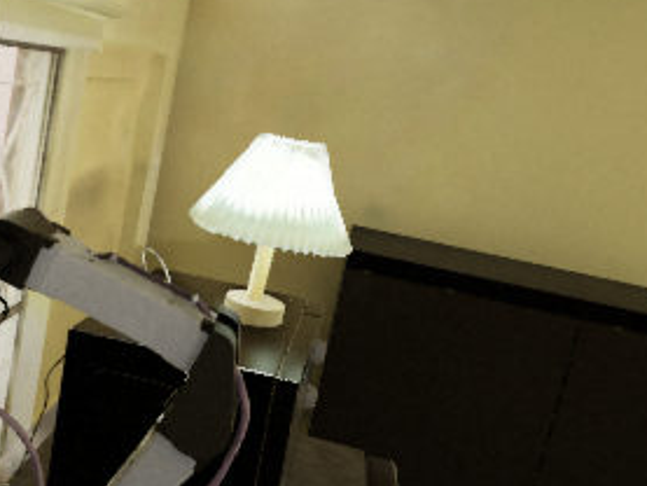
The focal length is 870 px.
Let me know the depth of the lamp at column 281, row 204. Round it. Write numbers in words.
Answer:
one hundred seventeen centimetres
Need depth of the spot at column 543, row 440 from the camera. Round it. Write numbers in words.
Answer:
two hundred twenty-three centimetres
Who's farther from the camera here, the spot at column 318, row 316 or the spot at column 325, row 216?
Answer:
the spot at column 318, row 316
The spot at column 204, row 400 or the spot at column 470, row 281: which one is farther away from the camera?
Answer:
the spot at column 470, row 281
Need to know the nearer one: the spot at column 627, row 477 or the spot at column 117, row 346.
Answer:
the spot at column 117, row 346
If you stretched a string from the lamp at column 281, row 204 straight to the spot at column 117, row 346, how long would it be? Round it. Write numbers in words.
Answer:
twenty-nine centimetres
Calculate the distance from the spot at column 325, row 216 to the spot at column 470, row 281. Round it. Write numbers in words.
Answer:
one hundred five centimetres
